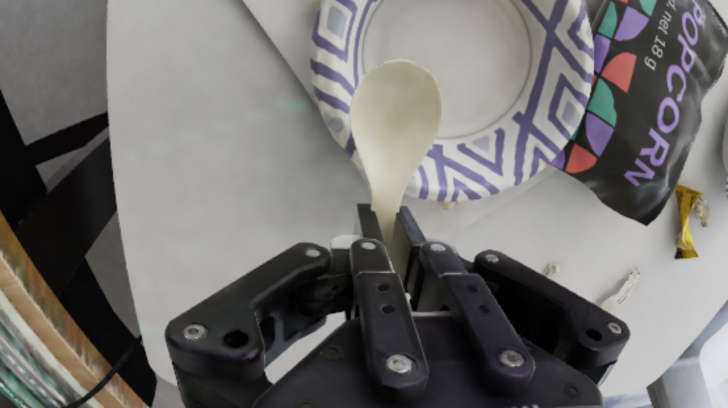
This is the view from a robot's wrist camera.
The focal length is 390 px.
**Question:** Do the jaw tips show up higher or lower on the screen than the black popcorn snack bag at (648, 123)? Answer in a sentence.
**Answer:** The jaw tips are lower in the picture.

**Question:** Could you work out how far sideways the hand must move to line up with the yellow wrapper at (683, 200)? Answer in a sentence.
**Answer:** The off-center distance of the yellow wrapper at (683, 200) from the gripper centerline is 0.294 meters right.

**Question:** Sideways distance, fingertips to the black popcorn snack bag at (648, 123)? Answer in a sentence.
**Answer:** The side-to-side move that centers the gripper on the black popcorn snack bag at (648, 123) is 0.161 meters right.

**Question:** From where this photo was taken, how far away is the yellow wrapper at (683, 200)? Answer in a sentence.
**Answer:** The estimated depth of the yellow wrapper at (683, 200) from the camera is 0.233 meters.

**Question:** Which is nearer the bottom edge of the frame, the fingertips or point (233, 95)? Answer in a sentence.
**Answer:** The fingertips are nearer the bottom of the frame than point (233, 95).

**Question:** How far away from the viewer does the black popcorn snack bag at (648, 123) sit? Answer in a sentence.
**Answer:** The black popcorn snack bag at (648, 123) has a depth from the camera of 0.158 meters.

